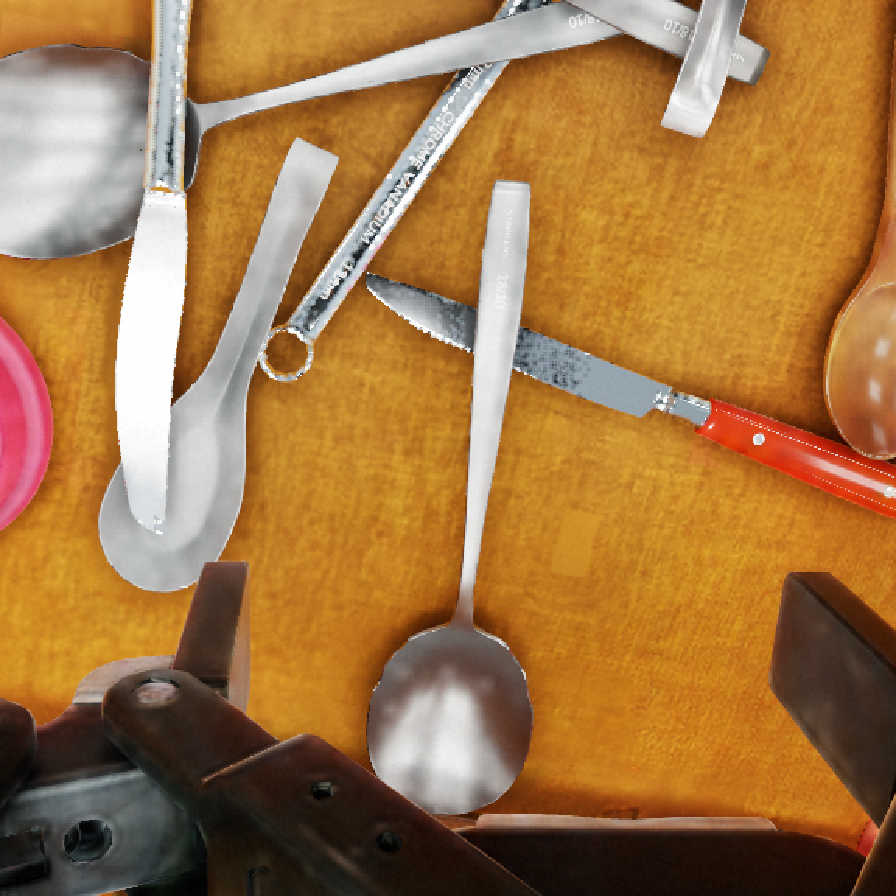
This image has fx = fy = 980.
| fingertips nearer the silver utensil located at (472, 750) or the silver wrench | silver wrench |
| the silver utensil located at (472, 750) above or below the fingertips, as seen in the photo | below |
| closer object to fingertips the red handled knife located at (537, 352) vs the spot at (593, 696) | red handled knife located at (537, 352) |
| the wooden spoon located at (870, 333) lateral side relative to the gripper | right |
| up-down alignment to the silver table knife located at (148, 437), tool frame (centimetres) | 1.7 down |
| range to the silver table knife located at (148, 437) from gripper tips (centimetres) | 18.2 |
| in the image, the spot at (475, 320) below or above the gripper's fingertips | above |
